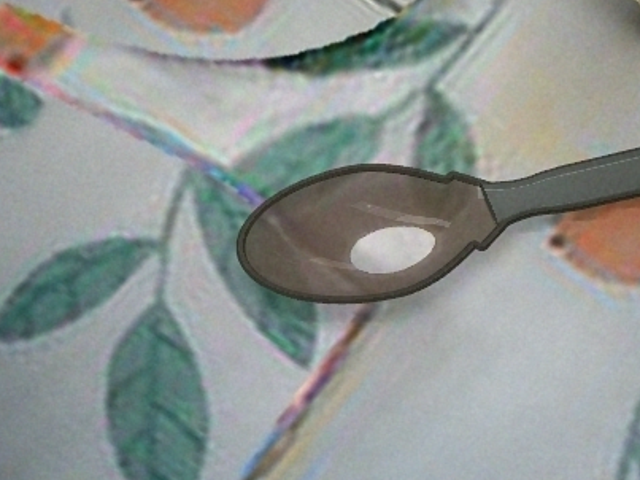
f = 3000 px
The camera is separated from the spoon @ column 304, row 240 by 56.6 cm.
The surface at column 293, row 97 sits 58.9 cm from the camera.
The estimated depth of the surface at column 566, row 342 from the camera is 55.6 cm.
distance from the spoon @ column 304, row 240 to the surface at column 400, row 318 is roughly 2.4 cm
